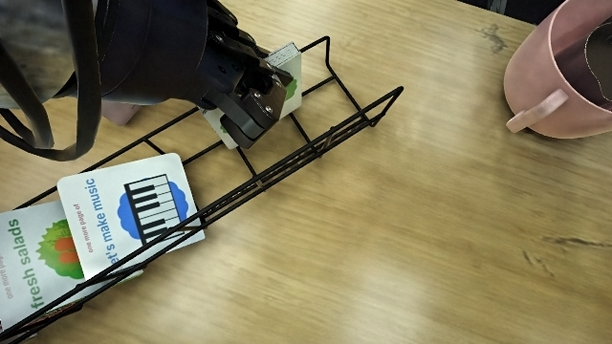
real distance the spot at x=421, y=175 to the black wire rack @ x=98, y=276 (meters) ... 0.30
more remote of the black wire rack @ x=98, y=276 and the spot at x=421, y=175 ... spot at x=421, y=175
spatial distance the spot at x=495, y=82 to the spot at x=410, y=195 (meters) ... 0.17
